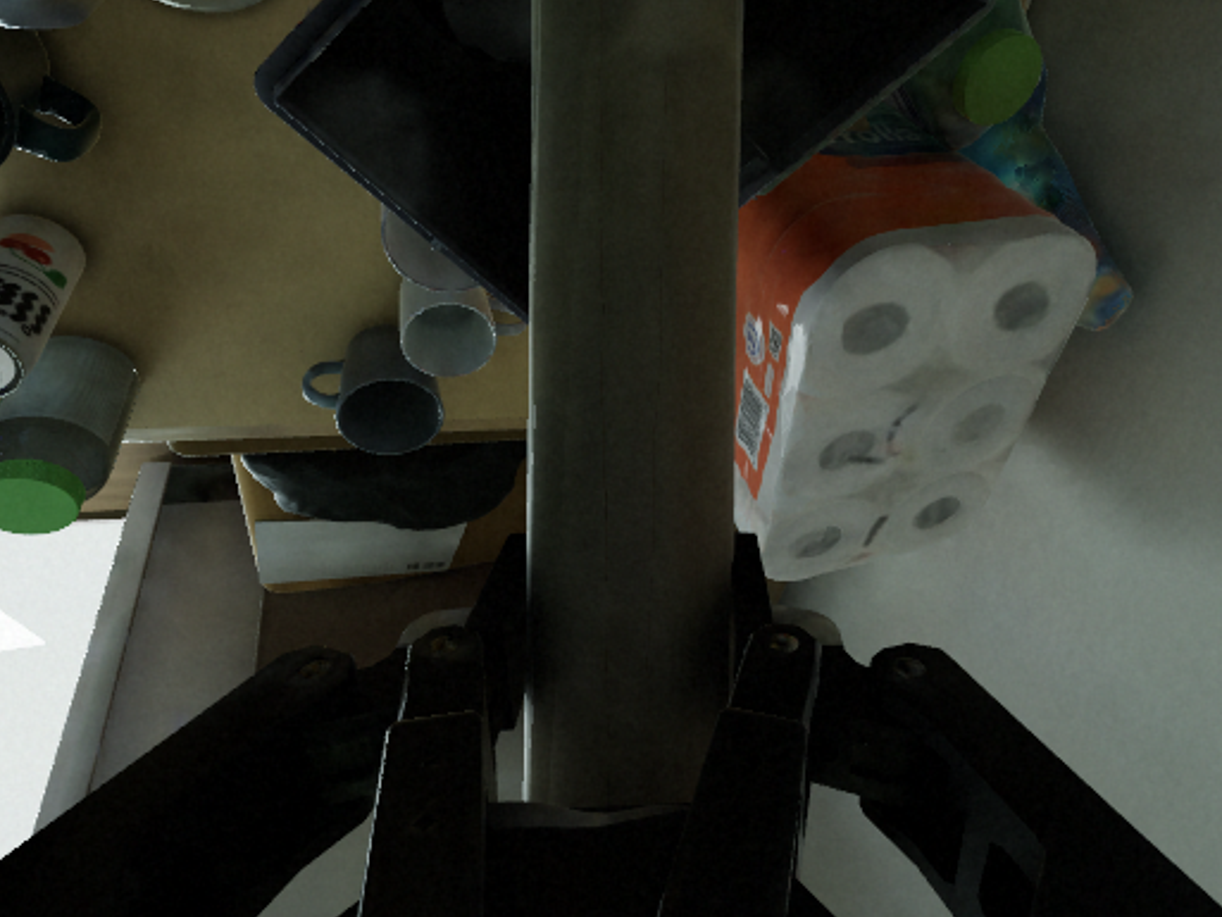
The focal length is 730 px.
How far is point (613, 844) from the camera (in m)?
0.09
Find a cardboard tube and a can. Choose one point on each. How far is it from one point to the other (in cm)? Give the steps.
Cardboard tube: pixel (611, 303), depth ≈ 13.8 cm
Can: pixel (8, 284), depth ≈ 46.9 cm
Difference in the image plane ≈ 42.3 cm
Depth difference = 46.9 - 13.8 = 33.1 cm
Straight-line distance = √(difference in the image plane² + depth difference²) = √(42.3² + 33.1²) = 53.7 cm
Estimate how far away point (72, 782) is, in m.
1.10
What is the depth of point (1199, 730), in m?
0.56
